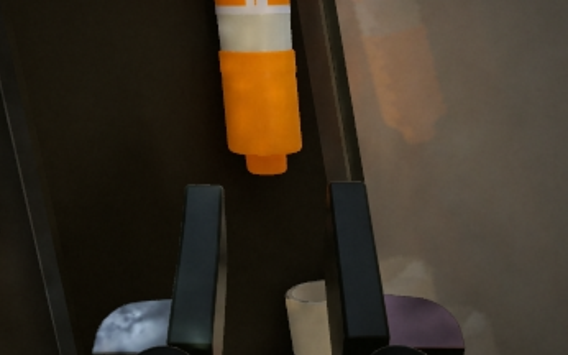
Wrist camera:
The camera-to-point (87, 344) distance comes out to 18.0 centimetres.
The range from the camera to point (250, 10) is 17.8 centimetres.
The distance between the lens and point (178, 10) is 18.8 centimetres.
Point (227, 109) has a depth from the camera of 18.4 centimetres.
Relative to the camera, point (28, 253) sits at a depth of 103.0 centimetres.
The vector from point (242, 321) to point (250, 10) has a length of 7.9 centimetres.
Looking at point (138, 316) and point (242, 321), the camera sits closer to point (138, 316).
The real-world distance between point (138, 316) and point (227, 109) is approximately 7.3 centimetres.
